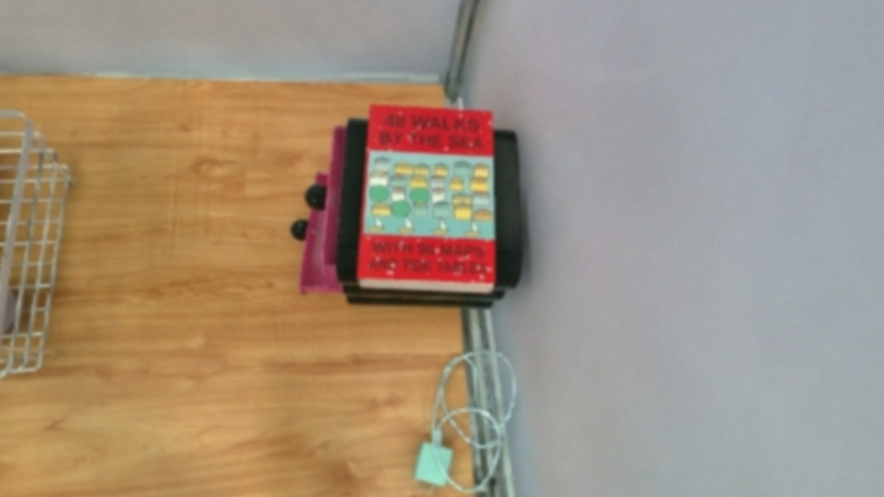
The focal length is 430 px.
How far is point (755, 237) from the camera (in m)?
0.20
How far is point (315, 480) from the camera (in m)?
0.54
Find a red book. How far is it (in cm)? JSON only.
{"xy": [450, 156], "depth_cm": 45.6}
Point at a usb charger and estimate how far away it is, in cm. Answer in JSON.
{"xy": [426, 464], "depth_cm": 53.5}
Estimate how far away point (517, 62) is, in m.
0.49
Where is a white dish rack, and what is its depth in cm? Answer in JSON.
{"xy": [42, 149], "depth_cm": 52.8}
